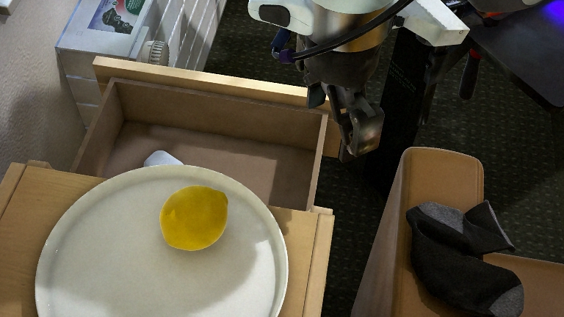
1. The point at (59, 34) and the yellow lemon located at (201, 225): which one is nearer to the camera? Answer in JSON.
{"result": "yellow lemon located at (201, 225)"}
2. Not the pixel distance, the real one: how far is the dark grey sock located at (501, 293) from the yellow lemon located at (201, 225) in inches? Answer in JSON.
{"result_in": 13.4}
3. What's the range from the camera to the point at (237, 179) in inches? Answer in JSON.
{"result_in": 38.6}
4. please estimate depth for the dark grey sock located at (501, 293)
Use inches. Answer in JSON.
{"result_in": 28.0}
5. Answer this for the image: the point at (435, 128) closer to the camera than the point at (201, 244)? Answer in JSON.
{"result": false}
